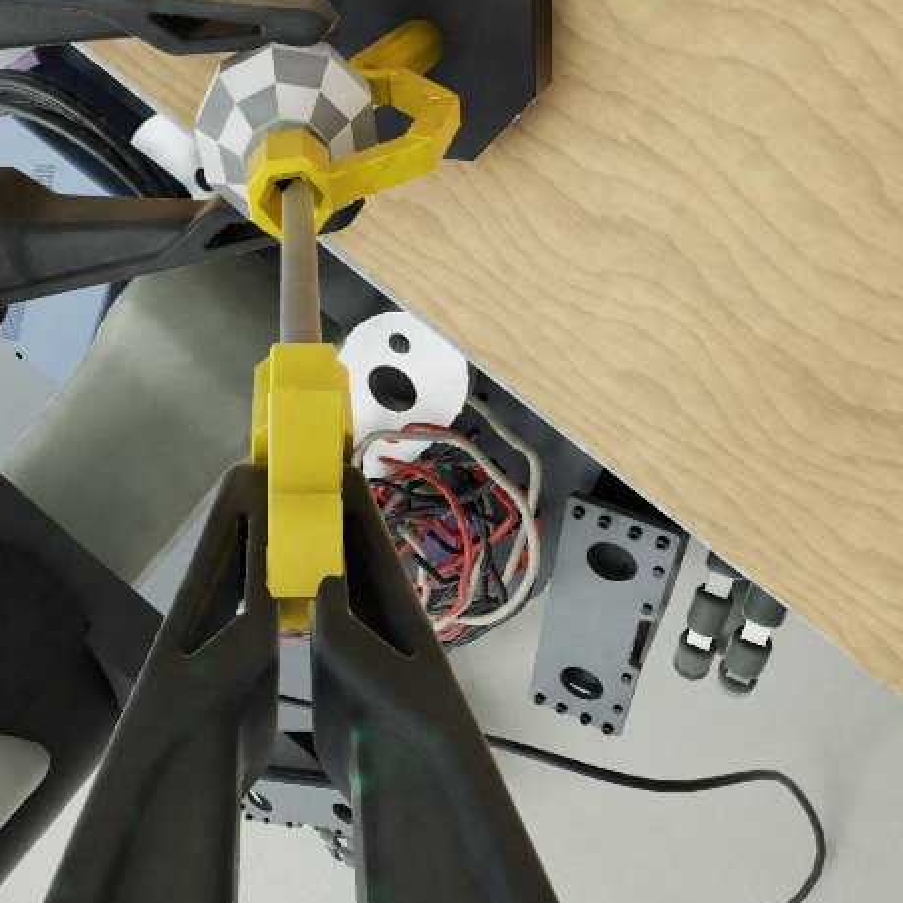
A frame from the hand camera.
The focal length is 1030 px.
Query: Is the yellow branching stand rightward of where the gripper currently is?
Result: Yes
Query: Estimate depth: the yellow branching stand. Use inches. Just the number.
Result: 6.5
